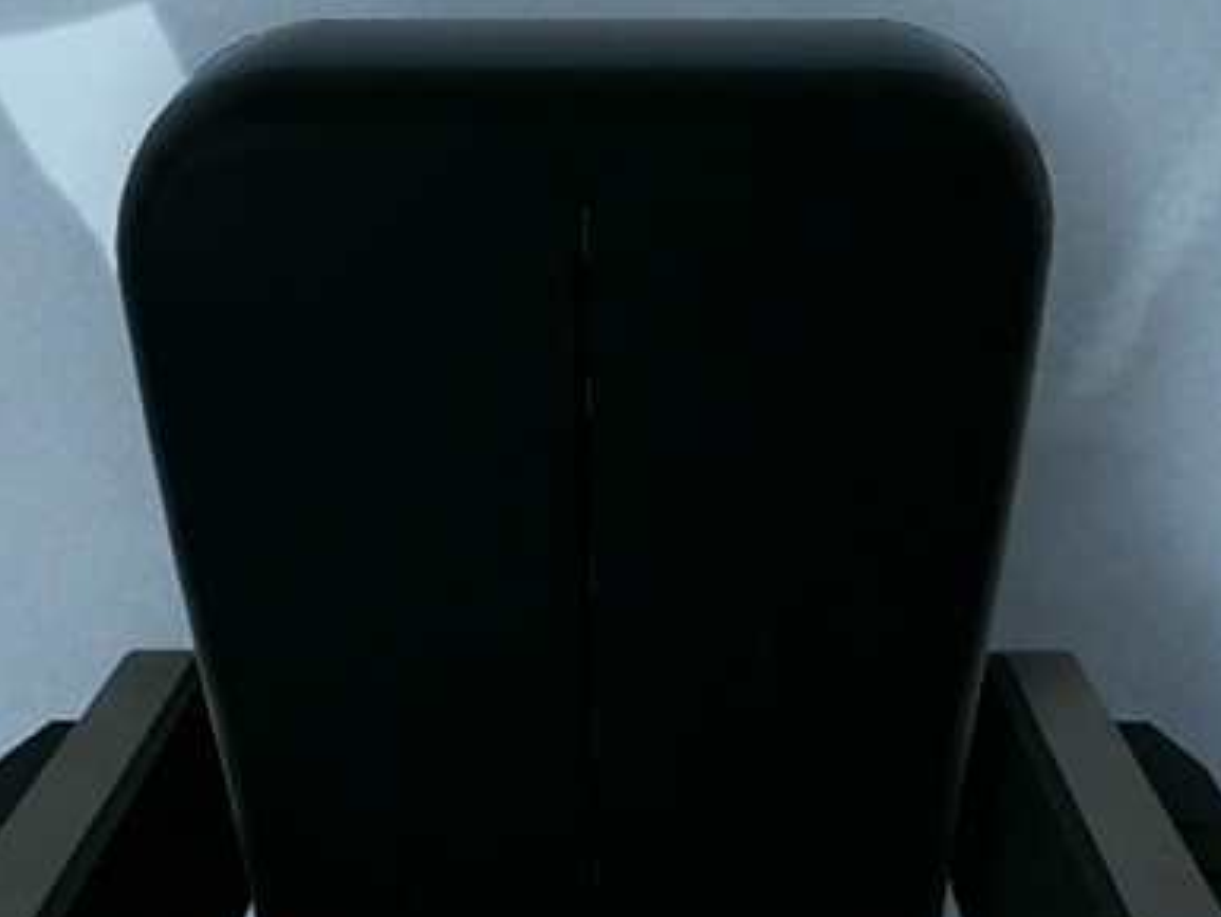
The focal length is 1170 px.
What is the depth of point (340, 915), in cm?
7.8
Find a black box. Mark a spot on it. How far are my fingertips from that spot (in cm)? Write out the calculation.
Where the fingertips would meet: pixel (603, 771), depth ~ 8.9 cm
Black box: pixel (429, 426), depth ~ 6.5 cm
Forward = object depth - fingertip depth = 6.5 - 8.9 = -2.4 cm
Right of the fingertips ~ -0.9 cm
Down from the fingertips ~ -2.6 cm
Straight-line distance = sqrt(forward**2 + right**2 + down**2) = sqrt((-2.4)**2 + (-0.9)**2 + (-2.6)**2) = 3.7 cm
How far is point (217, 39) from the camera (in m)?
0.10
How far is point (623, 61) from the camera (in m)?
0.06
